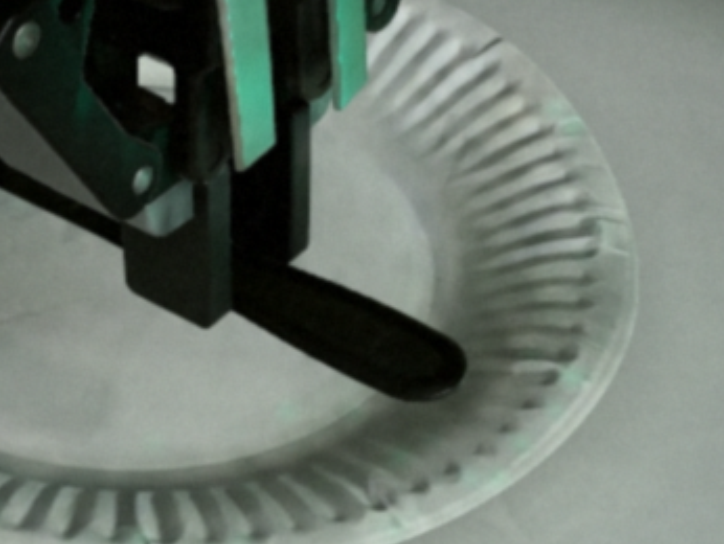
Tell me how far into the scene the point at <538, 151> sits, measured from the camera.
[a] 27.1 cm [b] 13.9 cm [c] 102.4 cm [d] 52.7 cm

[d] 52.7 cm

Depth to the point at <157, 312>, please.
[a] 26.8 cm [b] 90.3 cm [c] 49.2 cm [d] 165.8 cm

[c] 49.2 cm

Report the point-to-point distance between the black knife seen at <327, 316> and the point at <327, 30>.
[a] 45.7 cm [b] 22.7 cm [c] 5.6 cm [d] 11.3 cm

[c] 5.6 cm

Compute the depth of the black knife seen at <327, 316> in camera coordinates.
[a] 41.3 cm [b] 110.9 cm [c] 67.7 cm [d] 25.2 cm

[a] 41.3 cm

Camera-wise, the point at <185, 369> or the point at <327, 30>, which is closer?
[a] the point at <327, 30> [b] the point at <185, 369>

[a] the point at <327, 30>

Estimate the distance that separates the point at <352, 235> and the point at <396, 285>. In cm, please.

2.1 cm.

Along the viewing direction, how far away is the point at <404, 438>?
[a] 22.0 cm [b] 10.6 cm [c] 45.6 cm [d] 5.1 cm

[c] 45.6 cm

Let me know the depth of the point at <396, 285>.
[a] 50.6 cm [b] 90.7 cm

[a] 50.6 cm

